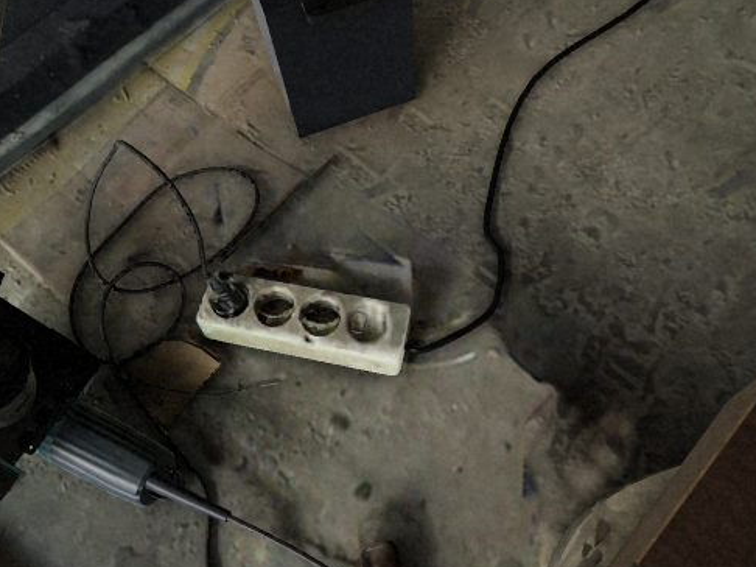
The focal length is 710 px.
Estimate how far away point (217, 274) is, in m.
0.702
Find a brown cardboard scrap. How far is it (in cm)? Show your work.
Position in the image: (190, 366)
Edge pixels: (141, 400), (190, 344)
Span in pixels = √((190 − 141)² + (400 − 344)²) = 74 px
True span ≈ 6.9 cm
Distance from the camera = focal length × true span / span in pixels = 710 × 6.9 / 74 = 66.2 cm
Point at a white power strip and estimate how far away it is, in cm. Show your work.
Position in the image: (287, 324)
Edge pixels: (202, 300), (407, 341)
Span in pixels = √((407 − 202)² + (341 − 300)²) = 209 px
True span ≈ 20.1 cm
Distance from the camera = focal length × true span / span in pixels = 710 × 20.1 / 209 = 68.3 cm
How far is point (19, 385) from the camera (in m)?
0.442
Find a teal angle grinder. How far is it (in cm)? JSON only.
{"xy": [106, 446], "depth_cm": 60.4}
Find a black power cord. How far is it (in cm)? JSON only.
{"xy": [204, 270], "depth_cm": 63.9}
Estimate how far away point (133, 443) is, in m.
0.608
